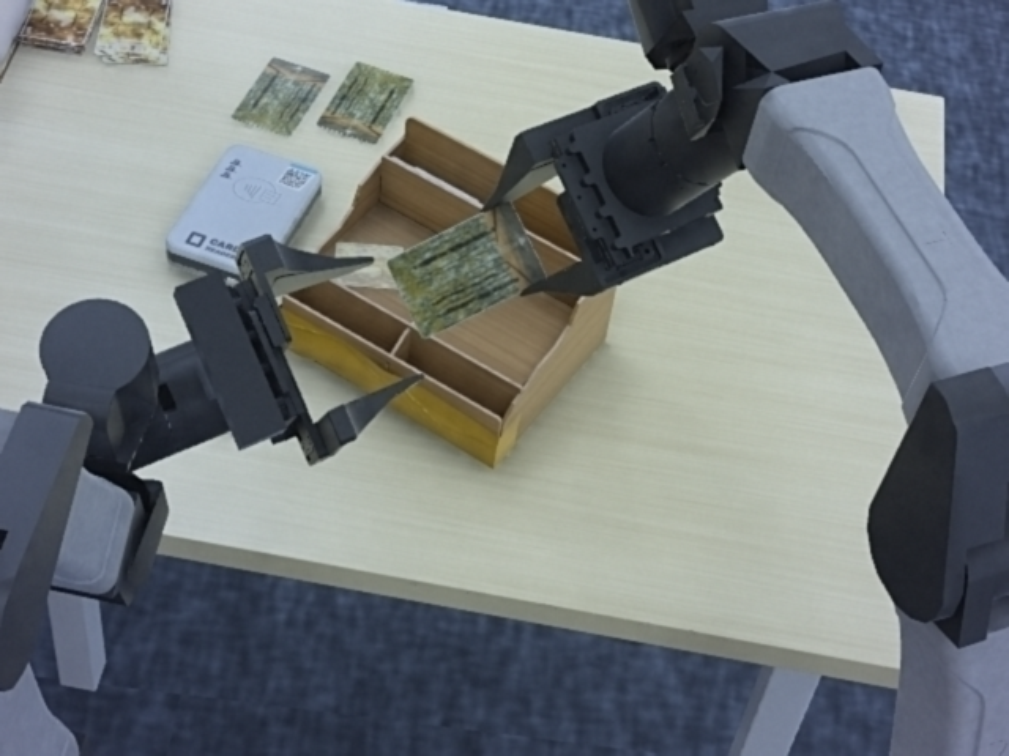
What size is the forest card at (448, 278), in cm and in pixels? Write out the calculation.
True span ≈ 8.6 cm
Opposite edges: (403, 301), (529, 238)
Span in pixels = sqrt((529 - 403)^2 + (301 - 238)^2) = 141 px
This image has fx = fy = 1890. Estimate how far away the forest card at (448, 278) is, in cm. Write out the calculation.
Distance = focal length * true span / span in pixels = 1890 * 8.6 / 141 = 115.3 cm
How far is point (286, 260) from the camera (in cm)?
106.5
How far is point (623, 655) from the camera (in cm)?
211.9
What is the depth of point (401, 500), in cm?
131.2
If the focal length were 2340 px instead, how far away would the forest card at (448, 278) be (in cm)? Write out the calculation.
Distance = focal length * true span / span in pixels = 2340 * 8.6 / 141 = 142.7 cm
